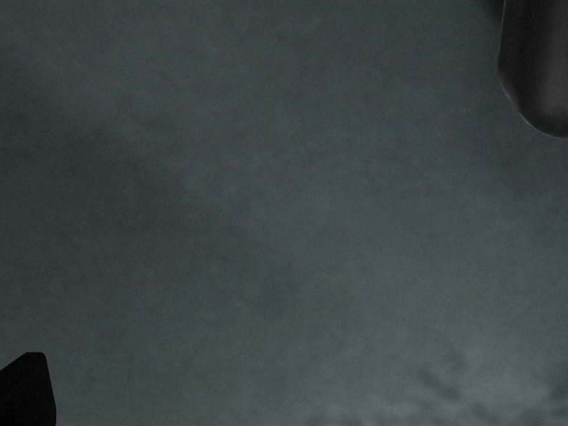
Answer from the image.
Please tell me the depth of the point at (177, 25) as seen from the camera. Measure in mm. Number only. 410
In this picture, how far from the camera is the point at (490, 143), in mm? Number only. 450
Tell me how far it is between the point at (259, 319) and the point at (177, 25). Measure in mm. Number only. 192
ok so the point at (98, 37) and the point at (259, 319), which one is further away from the camera in this shot point at (259, 319)
Work out how far the point at (451, 268) is from the camera's viewpoint. Measure in mm. Number only. 493
From the camera, how far is the point at (55, 303), in mm? Number only. 497
